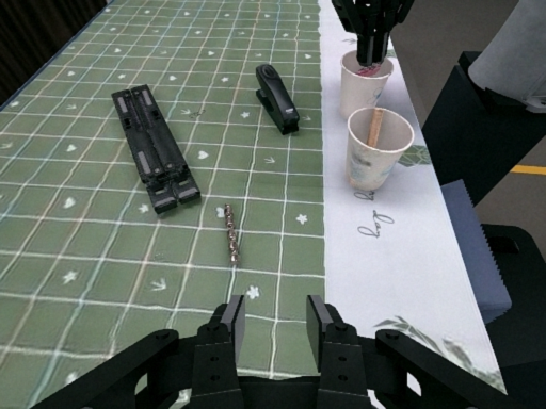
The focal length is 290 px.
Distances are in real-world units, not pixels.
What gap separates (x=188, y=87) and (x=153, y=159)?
19.5 cm

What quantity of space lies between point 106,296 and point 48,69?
51.2 centimetres

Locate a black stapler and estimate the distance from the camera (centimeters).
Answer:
[288,121], 41.9 centimeters

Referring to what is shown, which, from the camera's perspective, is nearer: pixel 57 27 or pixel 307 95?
pixel 307 95

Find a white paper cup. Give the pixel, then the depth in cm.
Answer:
[360,162], 33.3 cm

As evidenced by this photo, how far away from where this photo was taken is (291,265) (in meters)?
0.313

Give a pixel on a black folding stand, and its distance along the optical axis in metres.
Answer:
[148,172], 0.372 metres

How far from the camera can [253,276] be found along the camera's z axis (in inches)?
12.06

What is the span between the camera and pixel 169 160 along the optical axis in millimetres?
385

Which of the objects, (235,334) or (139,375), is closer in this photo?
(139,375)

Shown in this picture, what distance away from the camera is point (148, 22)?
26.37 inches

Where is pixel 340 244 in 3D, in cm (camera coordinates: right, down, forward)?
(7.8, 4.6, 32.8)

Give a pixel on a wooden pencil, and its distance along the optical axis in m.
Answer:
[375, 127], 0.344 m

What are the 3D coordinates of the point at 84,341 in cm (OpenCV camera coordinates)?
(-17.7, 12.9, 26.8)

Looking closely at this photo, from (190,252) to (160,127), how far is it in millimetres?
212

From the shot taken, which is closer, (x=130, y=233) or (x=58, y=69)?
(x=130, y=233)

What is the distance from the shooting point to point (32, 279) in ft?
0.996

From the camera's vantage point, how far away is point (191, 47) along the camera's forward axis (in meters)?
0.601

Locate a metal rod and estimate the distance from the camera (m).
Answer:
[227, 213], 0.342 m

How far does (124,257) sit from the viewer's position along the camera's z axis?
320 millimetres

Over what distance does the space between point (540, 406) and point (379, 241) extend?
0.277m

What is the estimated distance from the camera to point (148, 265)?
0.314 metres
